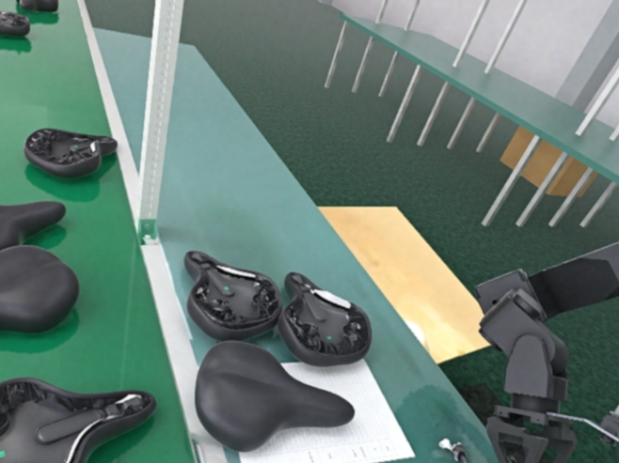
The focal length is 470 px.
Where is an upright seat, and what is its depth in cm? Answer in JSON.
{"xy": [260, 405], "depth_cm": 71.5}
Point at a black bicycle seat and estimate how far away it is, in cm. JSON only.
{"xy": [39, 434], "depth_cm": 62.4}
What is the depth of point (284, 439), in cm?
75.4
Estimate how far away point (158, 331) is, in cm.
88.0
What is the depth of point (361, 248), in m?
1.628
